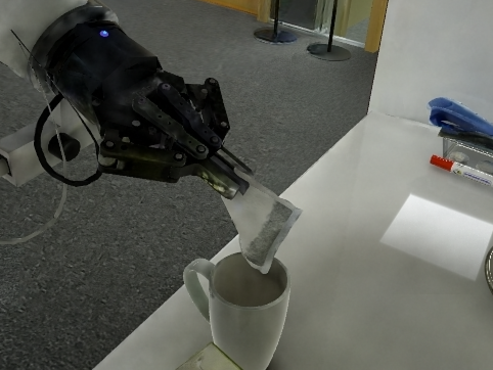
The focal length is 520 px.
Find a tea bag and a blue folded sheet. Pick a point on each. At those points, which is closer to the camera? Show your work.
Tea bag: pixel (262, 230), depth ~ 40.0 cm
Blue folded sheet: pixel (439, 117), depth ~ 82.6 cm
Compare the depths: 40.0 < 82.6
Closer: tea bag
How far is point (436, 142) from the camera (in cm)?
92.2
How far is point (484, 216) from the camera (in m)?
0.744
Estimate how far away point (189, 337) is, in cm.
50.7
